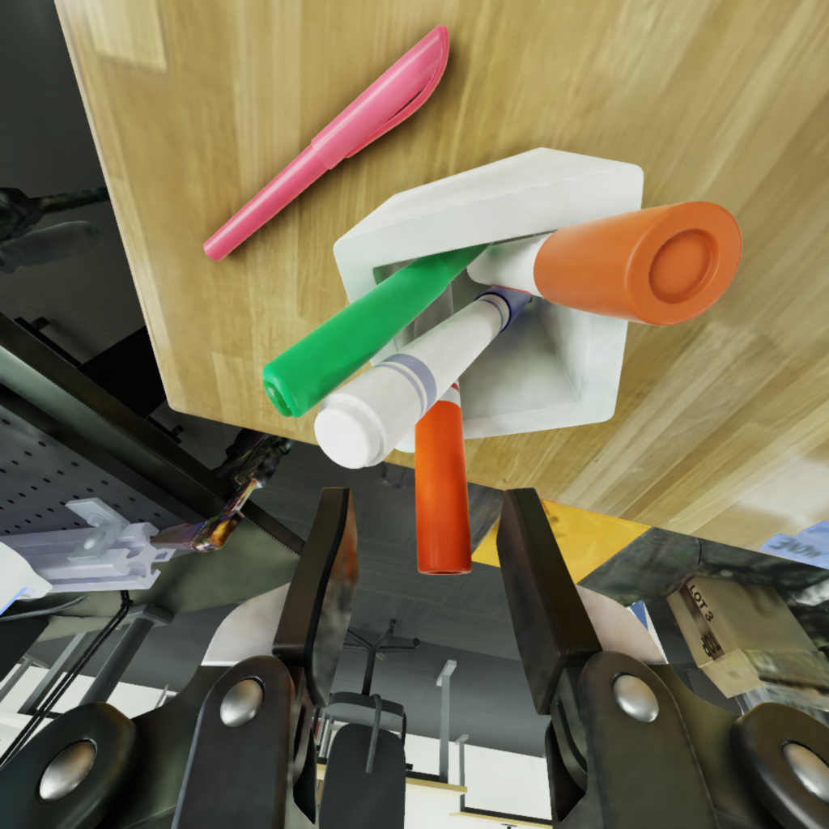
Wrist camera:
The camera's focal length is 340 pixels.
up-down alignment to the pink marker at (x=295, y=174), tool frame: 8.2 centimetres up.
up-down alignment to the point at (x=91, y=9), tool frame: 13.4 centimetres up.
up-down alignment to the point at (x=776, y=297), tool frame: 3.3 centimetres up.
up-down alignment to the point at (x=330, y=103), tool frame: 10.6 centimetres up.
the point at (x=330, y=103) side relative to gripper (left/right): Left.
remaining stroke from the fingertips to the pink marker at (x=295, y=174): 11.2 centimetres.
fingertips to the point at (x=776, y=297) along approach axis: 10.8 centimetres.
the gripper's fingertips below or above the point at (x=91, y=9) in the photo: Below.
